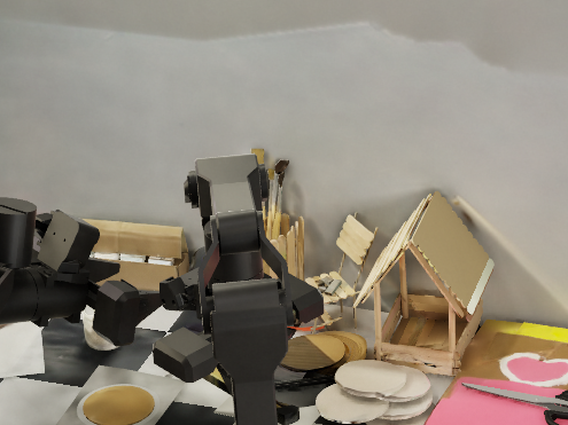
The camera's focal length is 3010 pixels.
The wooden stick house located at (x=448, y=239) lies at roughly 10.8 feet from the camera.
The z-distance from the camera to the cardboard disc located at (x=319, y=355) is 10.9 feet.
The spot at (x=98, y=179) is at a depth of 11.5 feet.
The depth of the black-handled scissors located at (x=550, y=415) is 10.5 feet.
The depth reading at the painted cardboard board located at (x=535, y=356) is 10.9 feet.
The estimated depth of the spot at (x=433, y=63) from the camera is 10.7 feet.
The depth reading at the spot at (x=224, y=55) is 11.0 feet.
